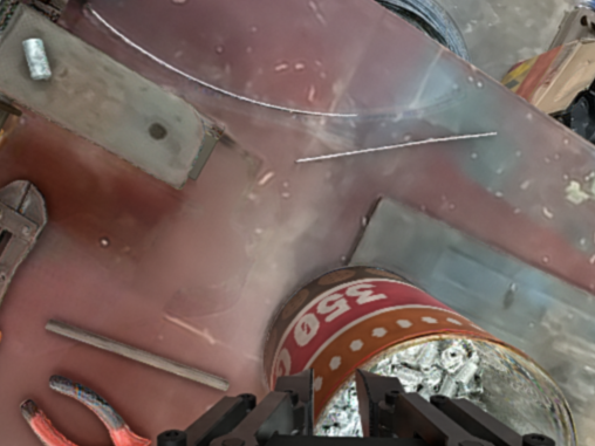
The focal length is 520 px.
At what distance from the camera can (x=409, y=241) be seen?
413 mm

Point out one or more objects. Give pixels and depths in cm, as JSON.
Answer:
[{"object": "flat bar", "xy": [182, 368], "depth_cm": 39.3}, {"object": "short white cylinder", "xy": [41, 68], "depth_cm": 25.8}]

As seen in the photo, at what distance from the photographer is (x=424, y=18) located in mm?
1233

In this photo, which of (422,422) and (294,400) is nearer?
(422,422)

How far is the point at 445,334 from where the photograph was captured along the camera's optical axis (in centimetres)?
25.3

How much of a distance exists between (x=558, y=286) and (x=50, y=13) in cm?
44.6

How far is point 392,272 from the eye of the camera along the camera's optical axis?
0.411 meters

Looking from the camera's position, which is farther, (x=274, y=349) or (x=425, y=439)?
(x=274, y=349)

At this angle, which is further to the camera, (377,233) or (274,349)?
(377,233)

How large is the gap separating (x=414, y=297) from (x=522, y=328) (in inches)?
6.80

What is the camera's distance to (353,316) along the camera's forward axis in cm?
30.5

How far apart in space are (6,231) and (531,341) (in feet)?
1.375

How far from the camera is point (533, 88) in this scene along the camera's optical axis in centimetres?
112.1

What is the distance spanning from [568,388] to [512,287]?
108 millimetres

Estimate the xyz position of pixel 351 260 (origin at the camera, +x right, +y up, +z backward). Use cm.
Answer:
(4.3, -2.9, -40.7)

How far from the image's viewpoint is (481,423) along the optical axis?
0.417 feet

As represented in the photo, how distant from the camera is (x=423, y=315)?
0.285 m

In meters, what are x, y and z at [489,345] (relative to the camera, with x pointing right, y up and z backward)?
(0.122, -0.078, -0.333)
